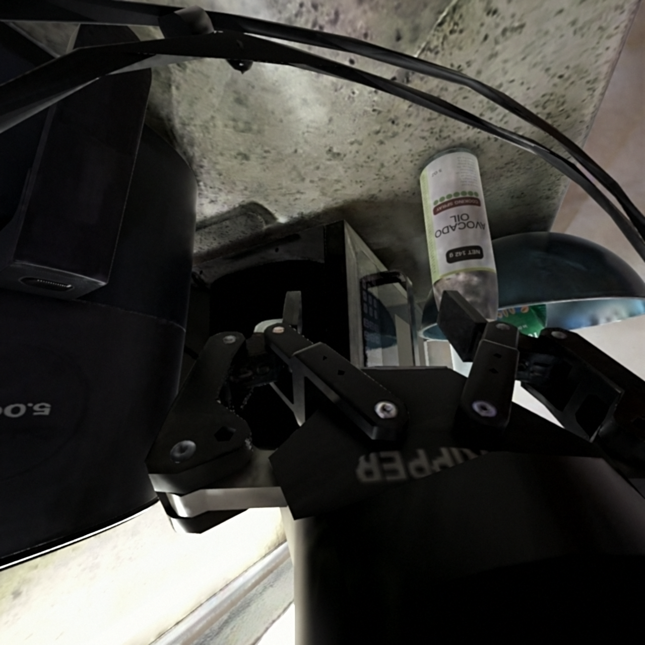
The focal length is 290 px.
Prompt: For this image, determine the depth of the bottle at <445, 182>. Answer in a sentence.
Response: By my estimate, the bottle at <445, 182> is 262 mm from the camera.

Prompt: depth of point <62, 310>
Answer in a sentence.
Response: The distance between the lens and point <62, 310> is 166 mm.

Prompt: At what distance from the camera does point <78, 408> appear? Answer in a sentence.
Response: The photo places point <78, 408> at a depth of 168 mm.

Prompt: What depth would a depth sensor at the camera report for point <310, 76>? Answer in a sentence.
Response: In camera coordinates, point <310, 76> has a depth of 203 mm.

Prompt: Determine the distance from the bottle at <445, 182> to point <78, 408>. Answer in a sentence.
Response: Taking depth into account, the bottle at <445, 182> and point <78, 408> are 318 mm apart.

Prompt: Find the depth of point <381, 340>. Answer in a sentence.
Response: In this image, the depth of point <381, 340> is roughly 379 mm.

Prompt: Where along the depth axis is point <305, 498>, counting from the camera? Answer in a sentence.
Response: The camera is separated from point <305, 498> by 63 mm.

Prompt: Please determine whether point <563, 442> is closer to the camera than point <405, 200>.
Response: Yes

